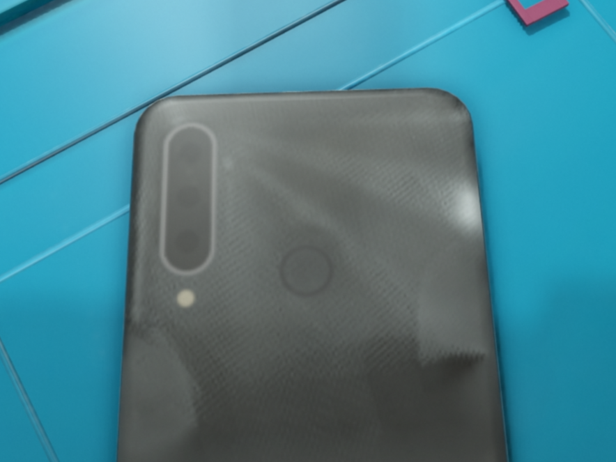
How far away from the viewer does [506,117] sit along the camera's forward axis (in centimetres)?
17.1

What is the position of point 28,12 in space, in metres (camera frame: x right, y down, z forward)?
(-0.069, -0.054, 0.184)

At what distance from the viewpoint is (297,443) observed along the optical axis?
141 millimetres

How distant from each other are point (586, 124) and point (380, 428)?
0.279 feet

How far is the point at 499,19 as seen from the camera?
0.180 meters

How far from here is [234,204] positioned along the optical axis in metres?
0.157

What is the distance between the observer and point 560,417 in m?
0.150

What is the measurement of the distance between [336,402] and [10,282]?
0.076 meters

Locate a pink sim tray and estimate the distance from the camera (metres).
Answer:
(555, 3), 0.178 metres

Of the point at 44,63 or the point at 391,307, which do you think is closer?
the point at 391,307

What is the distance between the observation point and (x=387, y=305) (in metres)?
0.149

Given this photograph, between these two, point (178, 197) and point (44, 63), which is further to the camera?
point (44, 63)

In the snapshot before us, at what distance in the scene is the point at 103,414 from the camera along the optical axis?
15.3 cm

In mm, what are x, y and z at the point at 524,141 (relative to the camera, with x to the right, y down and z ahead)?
(50, -20, 169)

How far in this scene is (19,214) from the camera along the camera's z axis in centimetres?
16.7

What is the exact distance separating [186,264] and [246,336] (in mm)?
20

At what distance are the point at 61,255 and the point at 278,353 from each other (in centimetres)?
5.4
